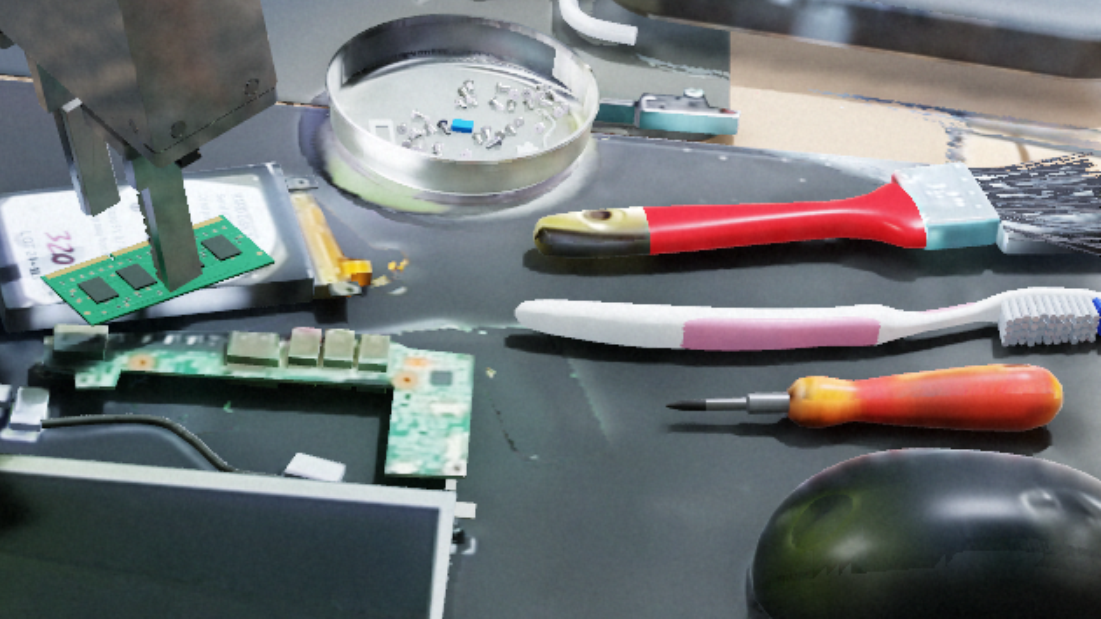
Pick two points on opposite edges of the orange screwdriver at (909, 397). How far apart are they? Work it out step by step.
Physical size ≈ 9.7 cm
Edge pixels: (743, 397), (1062, 397)
Size in pixels = 1062 − 743 = 319 px
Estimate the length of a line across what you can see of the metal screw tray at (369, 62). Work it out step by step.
Physical size ≈ 9.1 cm
Edge pixels: (330, 104), (599, 104)
Size in pixels = 599 − 330 = 269 px
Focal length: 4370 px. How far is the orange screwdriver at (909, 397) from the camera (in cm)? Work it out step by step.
Distance from the camera = focal length × physical size / size in pixels = 4370 × 9.7 / 319 = 132.9 cm
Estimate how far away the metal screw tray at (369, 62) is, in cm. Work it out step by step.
Distance from the camera = focal length × physical size / size in pixels = 4370 × 9.1 / 269 = 147.8 cm
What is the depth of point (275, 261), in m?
1.372
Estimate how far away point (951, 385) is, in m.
1.327
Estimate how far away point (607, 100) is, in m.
1.468
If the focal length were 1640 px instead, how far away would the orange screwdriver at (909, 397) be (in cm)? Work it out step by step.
Distance from the camera = focal length × physical size / size in pixels = 1640 × 9.7 / 319 = 49.9 cm
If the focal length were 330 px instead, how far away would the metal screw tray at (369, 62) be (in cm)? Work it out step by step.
Distance from the camera = focal length × physical size / size in pixels = 330 × 9.1 / 269 = 11.2 cm
